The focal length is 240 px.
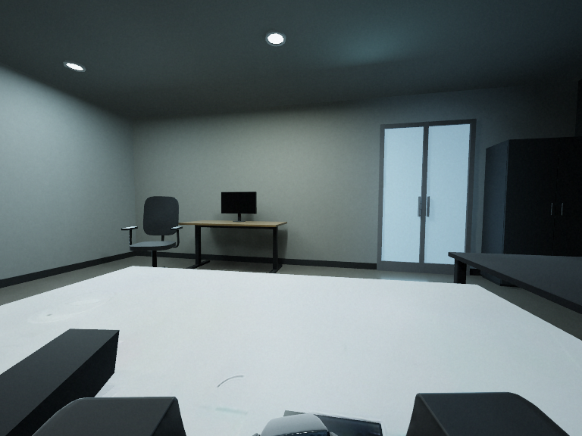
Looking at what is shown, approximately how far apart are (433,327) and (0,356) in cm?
74.8

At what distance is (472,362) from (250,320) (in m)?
0.387

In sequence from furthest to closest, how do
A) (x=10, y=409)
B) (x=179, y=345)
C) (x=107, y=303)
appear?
(x=107, y=303), (x=179, y=345), (x=10, y=409)

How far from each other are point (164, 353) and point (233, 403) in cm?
16.7

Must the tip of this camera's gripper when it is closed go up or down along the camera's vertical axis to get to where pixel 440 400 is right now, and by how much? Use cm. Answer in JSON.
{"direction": "up", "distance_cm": 8.4}

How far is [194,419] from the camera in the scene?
26.4 centimetres

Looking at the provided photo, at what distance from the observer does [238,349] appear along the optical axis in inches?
15.50

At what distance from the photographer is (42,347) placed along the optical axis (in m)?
0.113

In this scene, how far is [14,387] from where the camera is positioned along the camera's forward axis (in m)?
0.089

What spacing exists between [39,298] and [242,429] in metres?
0.688

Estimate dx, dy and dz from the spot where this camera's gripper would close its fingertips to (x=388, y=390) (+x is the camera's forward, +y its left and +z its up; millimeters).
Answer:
(185, -126, -110)

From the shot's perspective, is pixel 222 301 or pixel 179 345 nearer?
pixel 179 345

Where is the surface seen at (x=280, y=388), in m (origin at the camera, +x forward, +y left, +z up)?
(0.309, 0.014, -0.225)

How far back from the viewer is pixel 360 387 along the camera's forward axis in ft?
1.026

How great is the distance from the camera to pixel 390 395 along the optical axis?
0.982 feet

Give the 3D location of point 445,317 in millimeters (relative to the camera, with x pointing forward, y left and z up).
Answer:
(512, -337, -217)

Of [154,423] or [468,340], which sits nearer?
[154,423]

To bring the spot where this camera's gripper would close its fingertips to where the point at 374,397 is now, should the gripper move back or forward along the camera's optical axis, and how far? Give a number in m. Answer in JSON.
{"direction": "forward", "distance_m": 0.174}

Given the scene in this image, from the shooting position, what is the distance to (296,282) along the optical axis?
0.740 meters

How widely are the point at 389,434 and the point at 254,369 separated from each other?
0.612ft

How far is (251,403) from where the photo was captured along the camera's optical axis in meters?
0.285

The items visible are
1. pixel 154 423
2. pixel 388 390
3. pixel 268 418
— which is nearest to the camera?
pixel 154 423

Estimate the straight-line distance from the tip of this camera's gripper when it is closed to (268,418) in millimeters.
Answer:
184

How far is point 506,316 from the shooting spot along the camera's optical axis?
518mm

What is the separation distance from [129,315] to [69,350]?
0.493 m

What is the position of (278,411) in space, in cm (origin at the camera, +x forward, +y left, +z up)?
(27.5, 1.5, -22.6)

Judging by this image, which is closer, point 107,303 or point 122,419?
point 122,419
